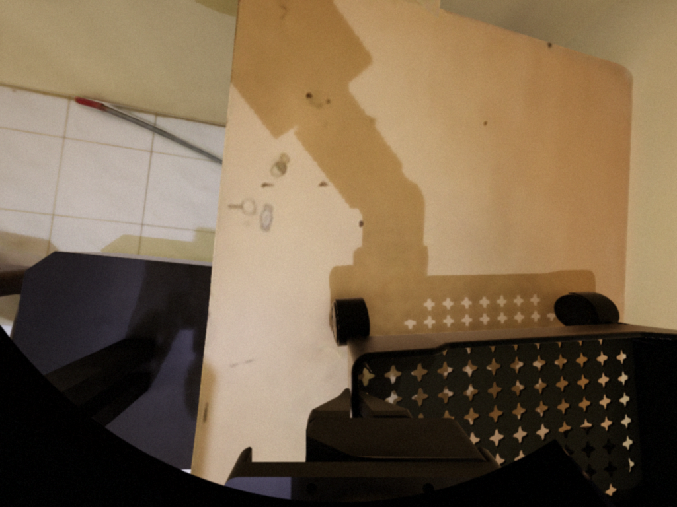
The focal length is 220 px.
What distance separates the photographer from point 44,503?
0.01 meters

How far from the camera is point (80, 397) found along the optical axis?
43.5cm

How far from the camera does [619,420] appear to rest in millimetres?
231

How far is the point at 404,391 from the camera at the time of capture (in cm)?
20.1

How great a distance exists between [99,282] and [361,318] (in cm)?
81.6

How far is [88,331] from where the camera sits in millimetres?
624

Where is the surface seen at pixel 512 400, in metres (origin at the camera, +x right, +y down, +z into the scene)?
(0.169, 0.143, 0.215)

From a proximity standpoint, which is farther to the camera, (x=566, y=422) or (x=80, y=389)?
(x=80, y=389)

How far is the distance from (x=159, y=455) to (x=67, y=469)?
99.7 centimetres

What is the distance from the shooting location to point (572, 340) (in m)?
0.18

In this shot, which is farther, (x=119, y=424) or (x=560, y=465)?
(x=119, y=424)

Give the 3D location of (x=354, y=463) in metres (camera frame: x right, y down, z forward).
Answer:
(0.006, 0.077, 0.081)

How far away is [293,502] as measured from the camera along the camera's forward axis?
0.039 ft

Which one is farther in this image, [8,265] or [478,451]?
[8,265]

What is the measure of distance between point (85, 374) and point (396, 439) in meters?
0.68

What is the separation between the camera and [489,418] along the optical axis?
0.21 meters

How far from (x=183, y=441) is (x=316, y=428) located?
863 mm
